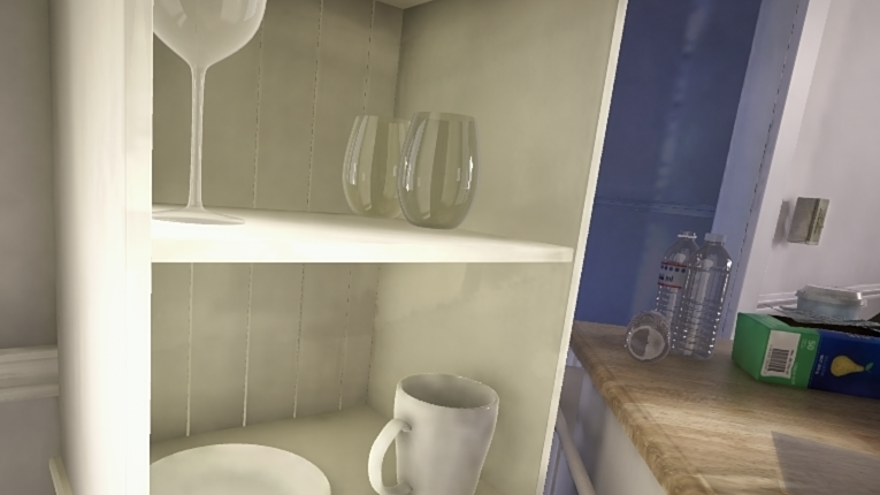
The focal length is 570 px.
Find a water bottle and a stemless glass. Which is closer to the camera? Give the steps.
Water bottle: at (712, 288), depth ≈ 87.9 cm
Stemless glass: at (453, 184), depth ≈ 52.1 cm
Compare the depths: 52.1 < 87.9
Answer: stemless glass
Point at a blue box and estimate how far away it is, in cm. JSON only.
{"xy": [762, 336], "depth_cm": 82.3}
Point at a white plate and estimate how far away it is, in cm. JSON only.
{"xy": [296, 494], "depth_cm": 52.1}
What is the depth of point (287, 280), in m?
0.65
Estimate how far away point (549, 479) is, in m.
1.17
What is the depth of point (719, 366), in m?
0.88
